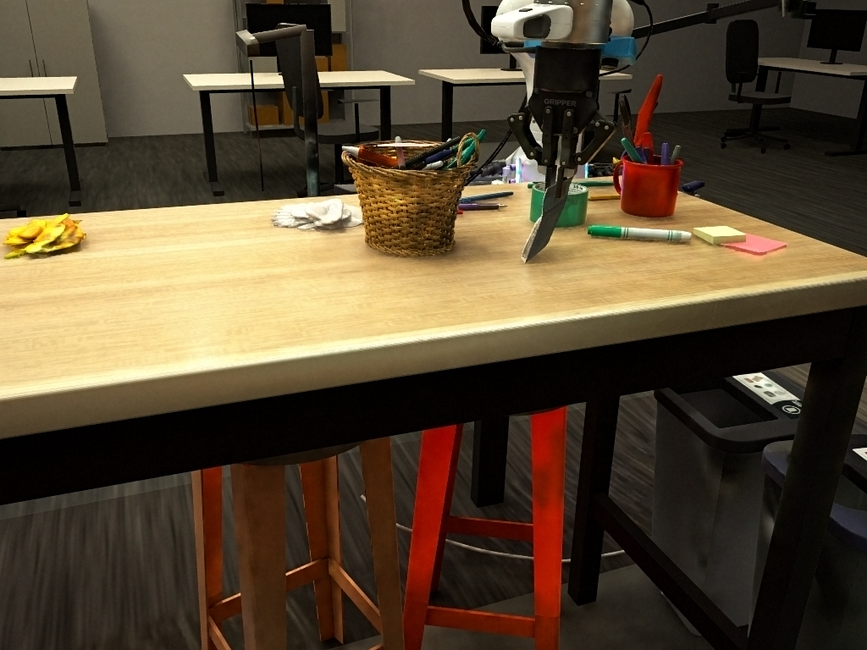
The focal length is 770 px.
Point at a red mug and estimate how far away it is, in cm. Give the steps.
Location: (649, 187)
Opposite edges: (639, 216), (648, 165)
Size in the image = sqrt((648 - 639)^2 + (216 - 165)^2) = 52 px
True size: about 7.9 cm
Depth = focal length * true size / size in the image = 770 * 7.9 / 52 = 117.0 cm
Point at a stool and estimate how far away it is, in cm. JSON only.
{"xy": [269, 622], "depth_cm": 118.0}
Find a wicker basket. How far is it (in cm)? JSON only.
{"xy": [435, 227], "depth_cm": 96.2}
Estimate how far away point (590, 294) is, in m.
0.859
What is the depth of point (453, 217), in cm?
99.6
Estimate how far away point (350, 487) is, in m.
2.174
